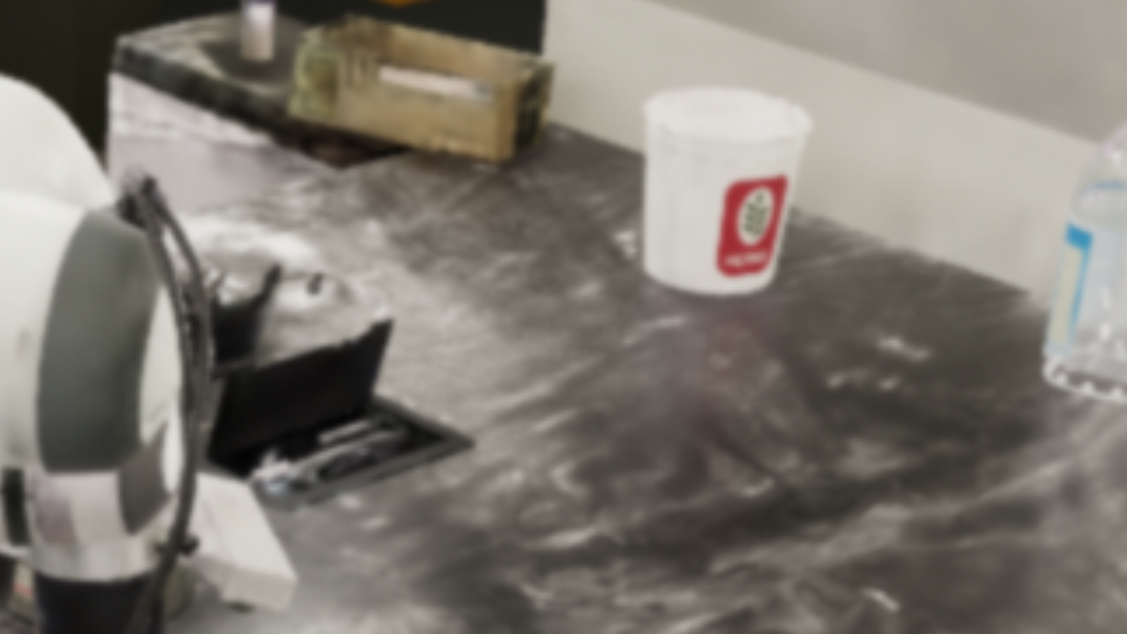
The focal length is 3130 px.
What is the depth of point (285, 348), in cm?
285.4
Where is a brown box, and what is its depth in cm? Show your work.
Location: (432, 99)
Edges: (294, 62), (545, 117)
Span in the image = sqrt((545 - 294)**2 + (117 - 62)**2) = 257 px
Physical span ~ 27.9 cm
Distance from the camera = focal length * physical span / span in the image = 3130 * 27.9 / 257 = 339.8 cm
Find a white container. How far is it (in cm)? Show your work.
Location: (694, 218)
Edges: (644, 190), (790, 190)
Span in the image = 790 - 644 = 146 px
Physical span ~ 13.8 cm
Distance from the camera = focal length * physical span / span in the image = 3130 * 13.8 / 146 = 295.8 cm
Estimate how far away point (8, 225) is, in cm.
121.4
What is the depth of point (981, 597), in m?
2.470
